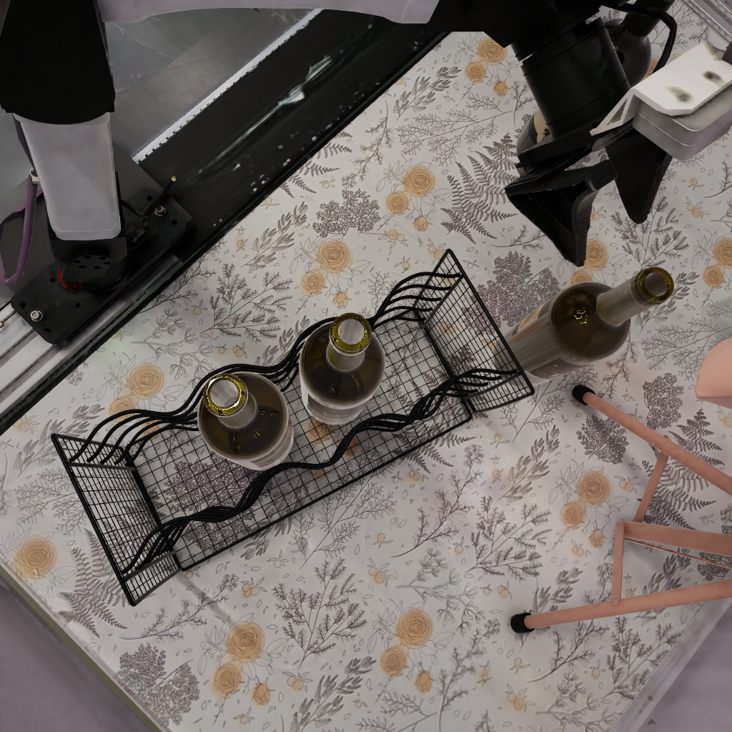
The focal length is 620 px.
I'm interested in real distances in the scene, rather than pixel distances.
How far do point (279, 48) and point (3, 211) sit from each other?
0.387 m

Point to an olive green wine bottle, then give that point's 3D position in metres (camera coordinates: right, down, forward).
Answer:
(592, 336), at (0.199, -0.026, 0.544)

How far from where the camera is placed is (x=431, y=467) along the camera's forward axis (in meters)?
0.716

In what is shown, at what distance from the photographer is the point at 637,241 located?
2.608 ft

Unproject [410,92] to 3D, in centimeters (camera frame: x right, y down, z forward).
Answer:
(5.7, -35.2, 80.0)

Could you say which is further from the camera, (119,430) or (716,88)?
(119,430)

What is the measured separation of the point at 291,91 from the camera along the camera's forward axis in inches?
30.62

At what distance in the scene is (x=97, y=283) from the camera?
2.179ft

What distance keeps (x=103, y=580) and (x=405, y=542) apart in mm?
327

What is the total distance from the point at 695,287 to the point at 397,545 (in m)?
0.498

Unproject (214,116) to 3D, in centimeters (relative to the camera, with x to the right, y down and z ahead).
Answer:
(-18.5, -30.6, 76.1)

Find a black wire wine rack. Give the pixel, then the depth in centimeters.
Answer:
(220,512), 57.5 centimeters

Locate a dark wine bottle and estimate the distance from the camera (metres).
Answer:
[336,392], 0.512 metres

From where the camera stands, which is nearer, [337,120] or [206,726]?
[206,726]

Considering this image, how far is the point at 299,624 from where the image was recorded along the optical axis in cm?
67.1

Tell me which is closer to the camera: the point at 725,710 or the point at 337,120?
the point at 725,710

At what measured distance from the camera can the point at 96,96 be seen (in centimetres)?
35.1

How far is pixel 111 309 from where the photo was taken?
710 mm

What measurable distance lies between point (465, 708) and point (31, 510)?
1.683ft

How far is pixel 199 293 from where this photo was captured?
724 millimetres
